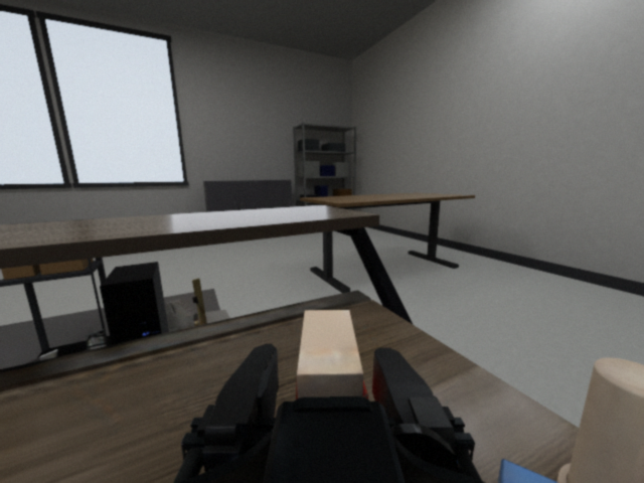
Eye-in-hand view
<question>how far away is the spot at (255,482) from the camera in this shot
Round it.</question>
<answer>Around 3 inches</answer>
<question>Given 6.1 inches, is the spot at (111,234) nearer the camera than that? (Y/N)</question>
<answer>N</answer>
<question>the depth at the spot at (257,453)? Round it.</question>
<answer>Around 3 inches</answer>
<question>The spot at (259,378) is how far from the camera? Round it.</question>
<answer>Around 4 inches</answer>
